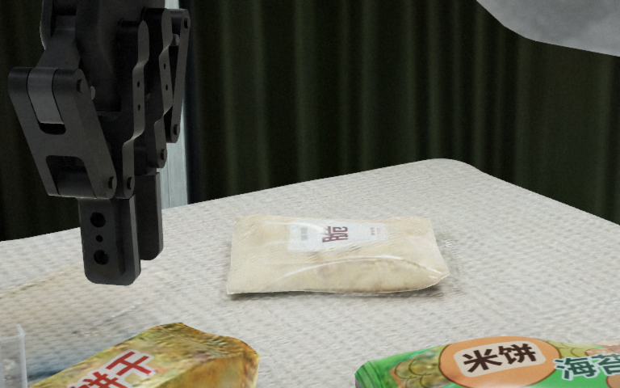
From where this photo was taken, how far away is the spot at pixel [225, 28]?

122.1 cm

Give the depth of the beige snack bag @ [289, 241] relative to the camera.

82.8 cm

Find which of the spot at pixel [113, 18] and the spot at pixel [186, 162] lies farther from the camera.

the spot at pixel [186, 162]

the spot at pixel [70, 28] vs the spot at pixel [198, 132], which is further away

the spot at pixel [198, 132]

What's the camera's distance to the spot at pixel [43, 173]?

45.3 cm

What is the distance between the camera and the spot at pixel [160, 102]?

49.6 cm

